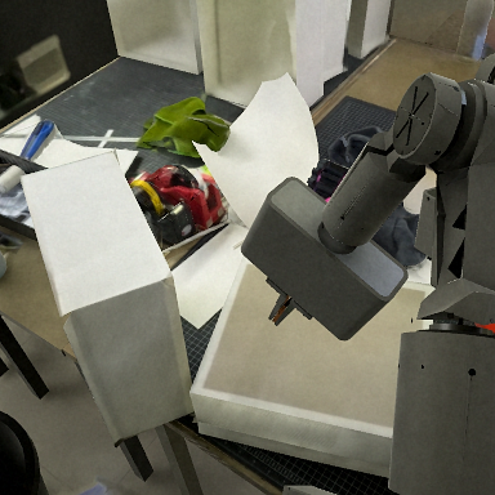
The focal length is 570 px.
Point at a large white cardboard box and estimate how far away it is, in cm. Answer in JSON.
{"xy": [77, 219], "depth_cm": 69.9}
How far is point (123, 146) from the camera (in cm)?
131.3
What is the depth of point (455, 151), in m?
0.36
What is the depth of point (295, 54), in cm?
123.0
